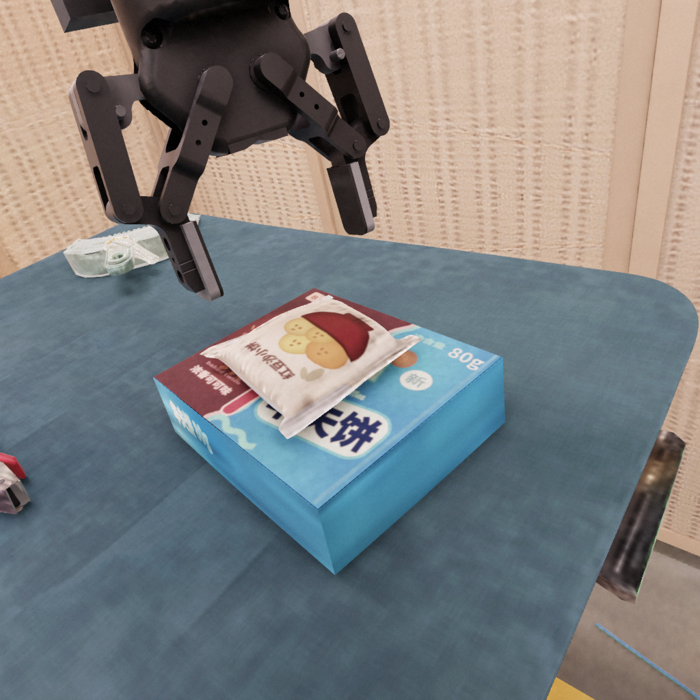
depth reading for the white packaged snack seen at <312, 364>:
30.1 cm
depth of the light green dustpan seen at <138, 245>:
61.5 cm
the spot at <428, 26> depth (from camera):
80.0 cm
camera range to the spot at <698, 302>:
78.7 cm
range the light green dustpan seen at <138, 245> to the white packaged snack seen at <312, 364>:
39.5 cm
